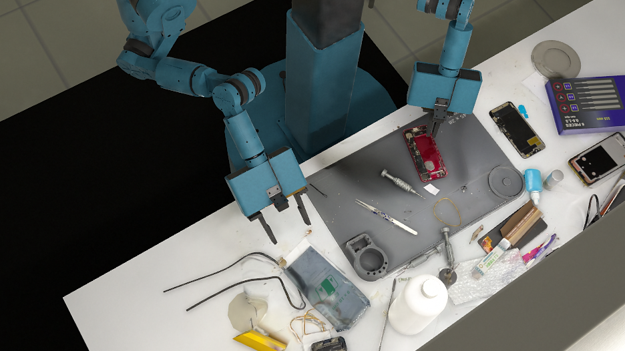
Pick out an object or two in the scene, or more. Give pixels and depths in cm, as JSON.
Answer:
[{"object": "purple box", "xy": [608, 93], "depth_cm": 158.5}, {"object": "grey repair mat", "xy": [491, 171], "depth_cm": 150.8}, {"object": "antistatic bag", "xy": [322, 287], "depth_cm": 137.7}, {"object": "large white plastic bottle", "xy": [407, 317], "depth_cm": 123.6}]

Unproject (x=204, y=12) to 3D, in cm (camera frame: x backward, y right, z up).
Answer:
(-256.9, -41.9, 63.4)

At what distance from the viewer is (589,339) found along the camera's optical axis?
1013 mm

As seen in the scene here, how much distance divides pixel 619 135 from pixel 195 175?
1.351m

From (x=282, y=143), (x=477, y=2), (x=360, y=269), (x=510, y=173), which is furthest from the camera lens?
(x=477, y=2)

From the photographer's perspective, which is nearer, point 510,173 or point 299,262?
point 299,262

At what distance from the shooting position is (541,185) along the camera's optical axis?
1.496 m

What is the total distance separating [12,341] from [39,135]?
70.8cm

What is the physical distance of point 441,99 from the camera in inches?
54.70

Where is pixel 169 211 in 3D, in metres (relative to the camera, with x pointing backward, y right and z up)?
(-2.225, -0.482, -0.123)

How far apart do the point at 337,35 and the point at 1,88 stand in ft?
4.816

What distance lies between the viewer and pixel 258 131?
6.749ft

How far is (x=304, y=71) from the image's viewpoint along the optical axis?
5.426ft

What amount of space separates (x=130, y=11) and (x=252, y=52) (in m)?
1.261

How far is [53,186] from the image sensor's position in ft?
7.361

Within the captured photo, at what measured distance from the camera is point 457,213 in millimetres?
1471

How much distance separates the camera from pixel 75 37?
8.185 feet

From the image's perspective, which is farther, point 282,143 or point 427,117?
point 282,143
